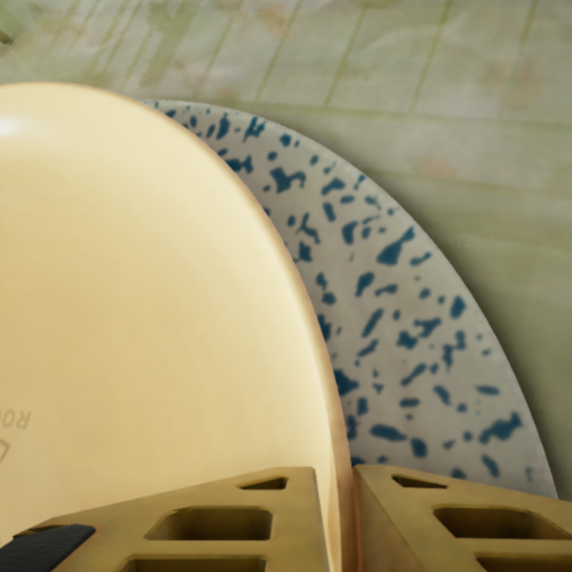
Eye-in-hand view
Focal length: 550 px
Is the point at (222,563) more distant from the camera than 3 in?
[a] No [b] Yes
a
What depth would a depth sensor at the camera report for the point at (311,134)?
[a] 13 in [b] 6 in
b
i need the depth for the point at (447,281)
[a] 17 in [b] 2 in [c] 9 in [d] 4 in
d
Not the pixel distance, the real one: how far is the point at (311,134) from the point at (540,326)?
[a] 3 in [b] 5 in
a
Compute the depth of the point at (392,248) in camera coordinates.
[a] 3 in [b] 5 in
b
